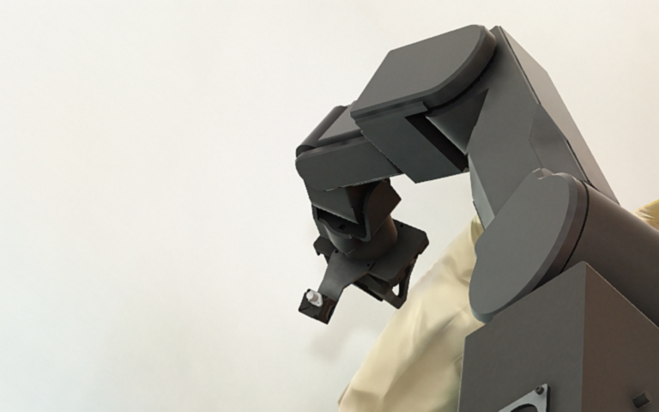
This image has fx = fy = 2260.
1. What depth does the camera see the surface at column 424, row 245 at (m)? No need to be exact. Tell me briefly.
2.2 m.
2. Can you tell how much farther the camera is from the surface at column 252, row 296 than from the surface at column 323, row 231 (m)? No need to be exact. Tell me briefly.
0.4 m farther.
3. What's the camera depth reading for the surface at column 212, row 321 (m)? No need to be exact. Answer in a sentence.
The surface at column 212, row 321 sits about 2.5 m away.
